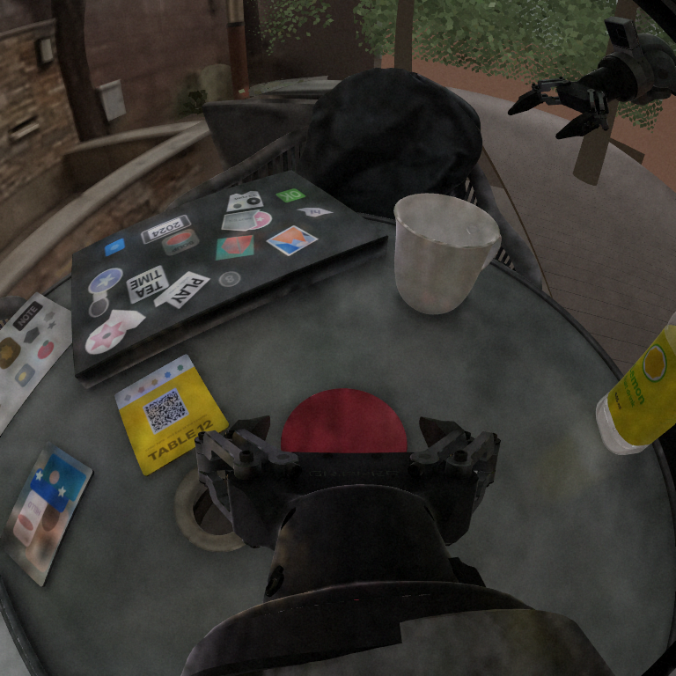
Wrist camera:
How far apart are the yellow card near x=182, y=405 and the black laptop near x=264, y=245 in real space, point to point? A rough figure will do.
Around 20 cm
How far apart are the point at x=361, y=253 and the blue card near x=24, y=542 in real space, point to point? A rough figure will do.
Around 44 cm
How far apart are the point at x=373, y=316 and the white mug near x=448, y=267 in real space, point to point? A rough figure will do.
Around 9 cm
